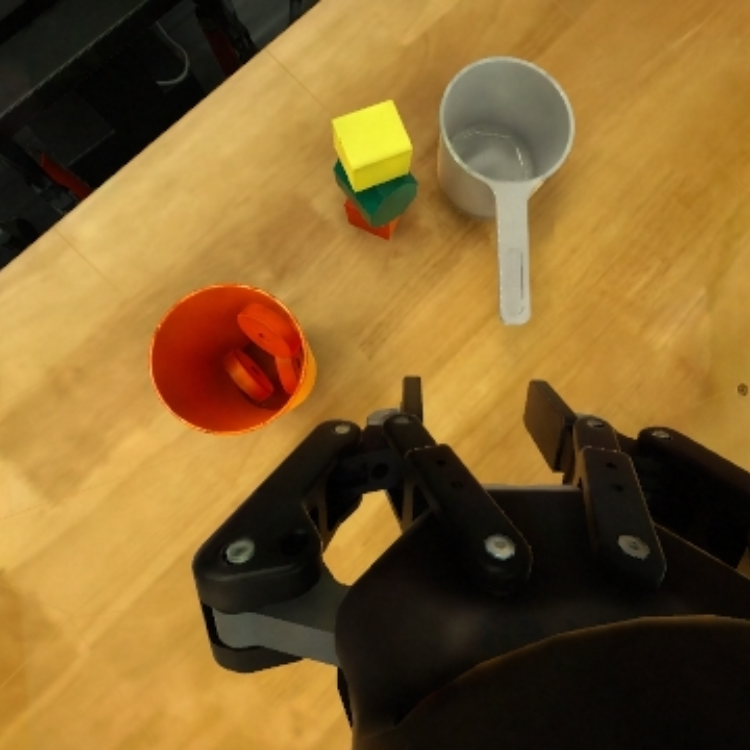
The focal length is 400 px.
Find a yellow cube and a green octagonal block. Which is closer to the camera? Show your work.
Yellow cube: pixel (361, 146), depth ≈ 20.3 cm
Green octagonal block: pixel (396, 201), depth ≈ 24.5 cm
Compare the depths: 20.3 < 24.5
Closer: yellow cube
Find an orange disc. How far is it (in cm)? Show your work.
Location: (238, 361)
Edges: (227, 354), (268, 395)
Size in pixels = √((268 - 227)² + (395 - 354)²) = 58 px
Real size ≈ 3.5 cm
Distance from the camera = focal length · real size / size in pixels = 400 · 3.5 / 58 = 24.1 cm
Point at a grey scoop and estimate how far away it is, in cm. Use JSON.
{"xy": [486, 180], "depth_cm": 24.3}
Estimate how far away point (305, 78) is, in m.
0.30
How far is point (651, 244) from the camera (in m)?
0.31
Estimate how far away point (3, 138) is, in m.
0.31
